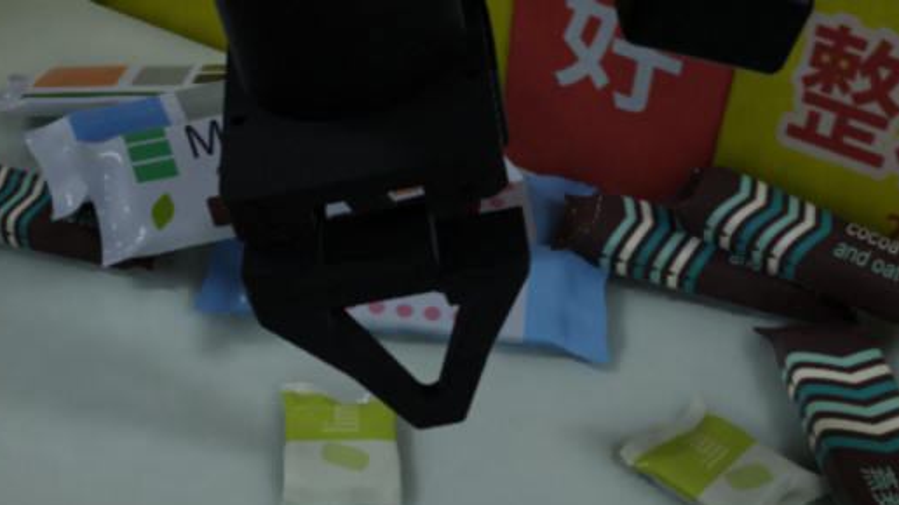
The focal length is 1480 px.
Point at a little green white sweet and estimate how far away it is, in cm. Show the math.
Position in the image: (342, 432)
Edges: (284, 452), (398, 452)
Apparent size = 398 - 284 = 114 px
Actual size ≈ 3.6 cm
Depth = focal length × actual size / apparent size = 1480 × 3.6 / 114 = 46.7 cm
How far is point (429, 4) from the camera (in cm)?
33.7
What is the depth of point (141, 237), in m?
0.490
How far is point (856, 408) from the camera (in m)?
0.486
